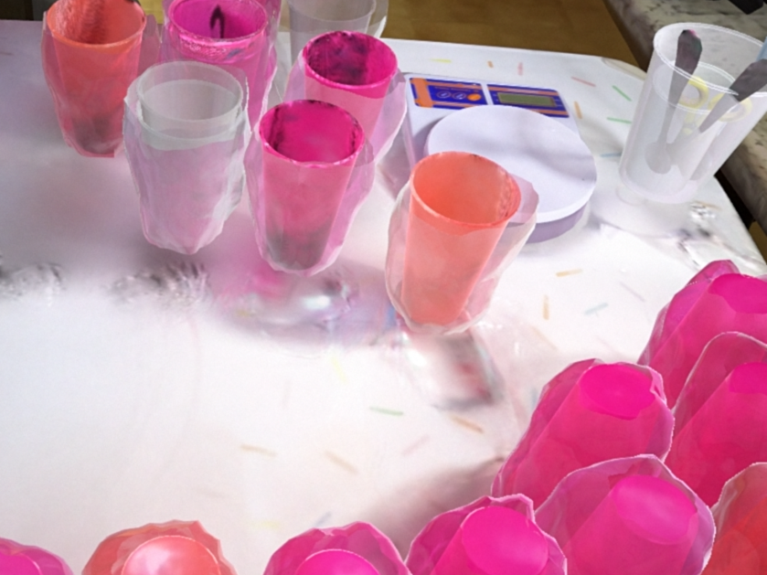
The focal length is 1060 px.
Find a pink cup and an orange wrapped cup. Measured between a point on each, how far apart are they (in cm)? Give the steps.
Pink cup: at (314, 154), depth ≈ 78.3 cm
Orange wrapped cup: at (465, 218), depth ≈ 75.8 cm
Gap across the image ≈ 11.8 cm
Depth gap = 78.3 − 75.8 = 2.5 cm
Straight-line distance = √(gap across the image² + depth gap²) = √(11.8² + 2.5²) = 12.1 cm
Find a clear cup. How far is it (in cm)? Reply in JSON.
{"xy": [203, 101], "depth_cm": 76.9}
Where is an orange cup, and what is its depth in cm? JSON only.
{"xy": [89, 29], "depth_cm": 84.6}
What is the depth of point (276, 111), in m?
0.75
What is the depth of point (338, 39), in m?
0.83
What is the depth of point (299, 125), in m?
0.77
